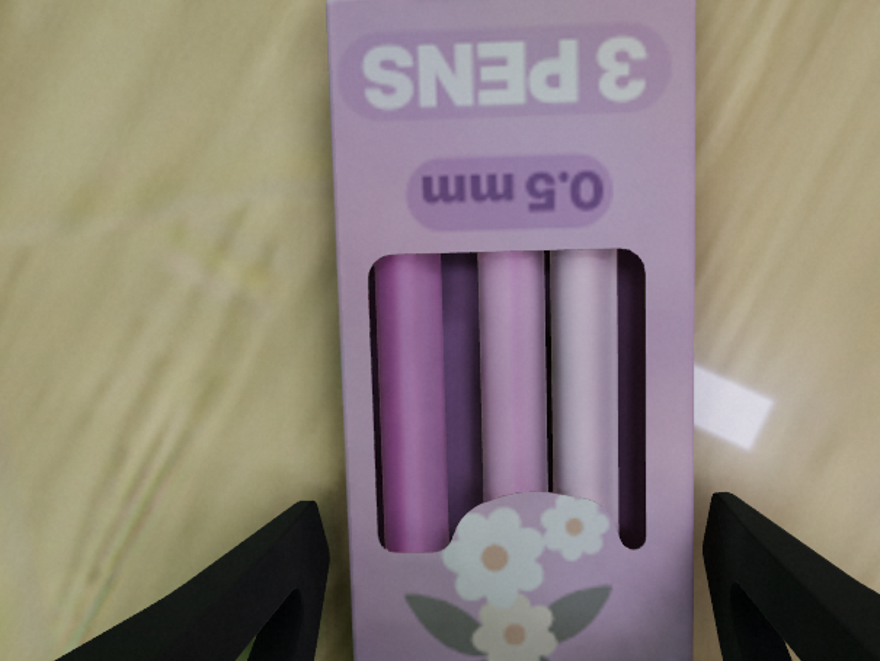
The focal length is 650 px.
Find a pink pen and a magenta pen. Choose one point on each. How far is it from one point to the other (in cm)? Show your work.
Pink pen: pixel (514, 357), depth ≈ 10.5 cm
Magenta pen: pixel (419, 313), depth ≈ 10.5 cm
Offset across the image ≈ 1.7 cm
Depth offset = 10.5 - 10.5 = 0.0 cm
Distance = √(offset across the image² + depth offset²) = √(1.7² + 0.0²) = 1.7 cm
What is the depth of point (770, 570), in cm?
8.4
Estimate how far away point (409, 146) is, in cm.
10.0
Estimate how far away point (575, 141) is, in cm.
9.9
